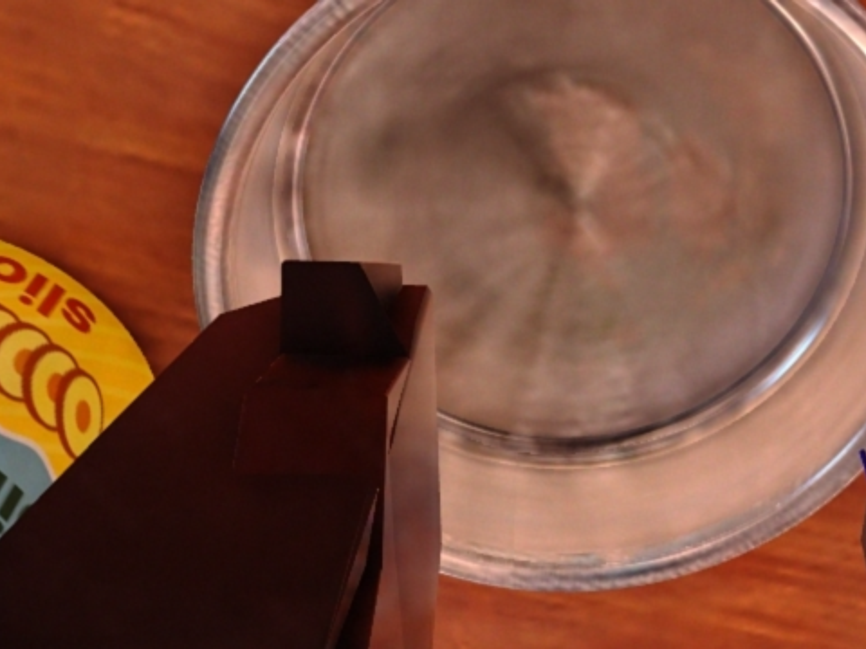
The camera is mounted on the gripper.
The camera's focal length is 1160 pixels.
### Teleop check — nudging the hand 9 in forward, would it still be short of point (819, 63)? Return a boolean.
false

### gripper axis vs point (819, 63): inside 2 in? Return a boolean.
true

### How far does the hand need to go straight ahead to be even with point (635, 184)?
3.9 in or so.

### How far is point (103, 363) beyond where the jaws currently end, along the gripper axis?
It's 3.4 in.

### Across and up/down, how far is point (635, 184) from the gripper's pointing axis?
Shift 0.2 in right and 0.9 in down.

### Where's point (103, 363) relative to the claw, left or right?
Point (103, 363)? left.

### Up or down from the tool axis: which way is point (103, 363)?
You'd move down.

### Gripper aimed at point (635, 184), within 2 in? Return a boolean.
true

